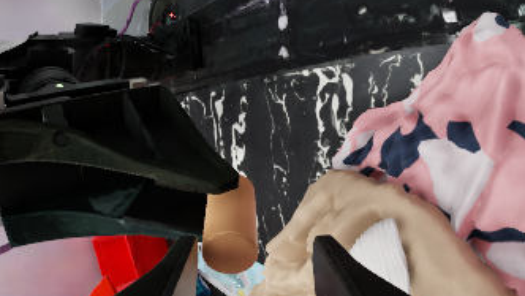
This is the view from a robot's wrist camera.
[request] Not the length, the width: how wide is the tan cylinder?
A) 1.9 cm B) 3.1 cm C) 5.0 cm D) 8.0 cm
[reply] A
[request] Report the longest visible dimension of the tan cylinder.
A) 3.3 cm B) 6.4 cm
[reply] A
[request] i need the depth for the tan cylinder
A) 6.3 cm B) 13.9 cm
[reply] B
